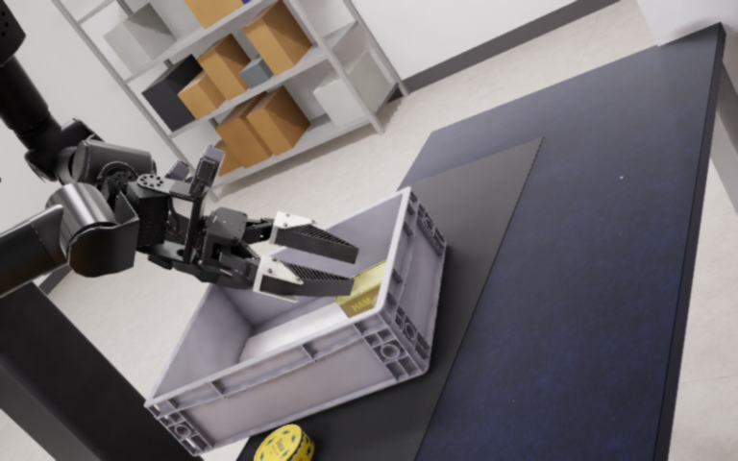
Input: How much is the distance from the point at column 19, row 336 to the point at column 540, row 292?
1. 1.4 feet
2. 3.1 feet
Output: 2
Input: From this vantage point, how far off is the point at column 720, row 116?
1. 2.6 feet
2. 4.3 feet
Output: 2
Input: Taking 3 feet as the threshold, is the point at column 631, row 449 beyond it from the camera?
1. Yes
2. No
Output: 2
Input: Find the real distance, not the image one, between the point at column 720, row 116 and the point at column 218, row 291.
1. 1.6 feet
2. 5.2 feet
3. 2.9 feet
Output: 3
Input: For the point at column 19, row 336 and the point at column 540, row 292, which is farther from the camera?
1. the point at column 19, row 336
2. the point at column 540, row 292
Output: 1
